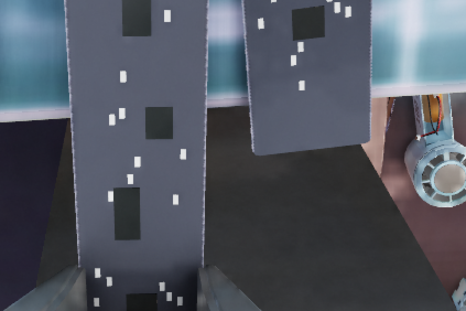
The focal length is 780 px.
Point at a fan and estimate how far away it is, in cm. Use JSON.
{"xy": [440, 171], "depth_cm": 67.9}
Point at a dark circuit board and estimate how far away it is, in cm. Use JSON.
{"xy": [294, 78], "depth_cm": 12.5}
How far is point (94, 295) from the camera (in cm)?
12.6
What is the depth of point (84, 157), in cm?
11.6
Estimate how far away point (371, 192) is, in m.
0.324
